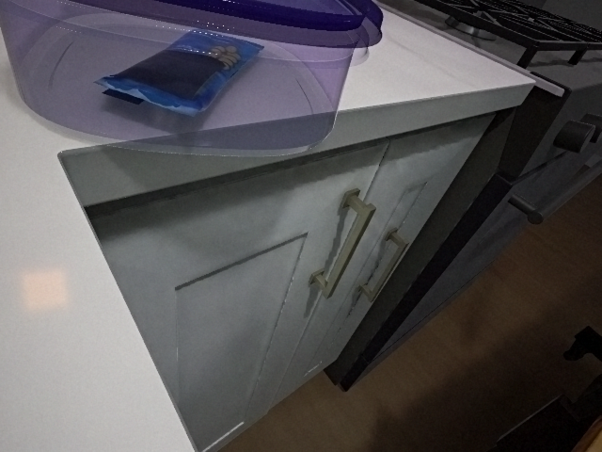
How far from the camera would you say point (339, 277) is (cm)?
It's about 39.0 cm away.

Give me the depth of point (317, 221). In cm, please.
About 33.7 cm from the camera.

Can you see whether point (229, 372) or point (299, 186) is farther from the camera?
Point (229, 372) is more distant.

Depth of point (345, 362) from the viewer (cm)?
About 94.8 cm.

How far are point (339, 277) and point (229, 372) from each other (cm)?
About 21.8 cm apart.

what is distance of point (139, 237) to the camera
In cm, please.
Estimated at 20.6 cm.

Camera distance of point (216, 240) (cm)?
I'd estimate 25.5 cm.

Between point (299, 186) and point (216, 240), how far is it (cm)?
They're about 7.8 cm apart.

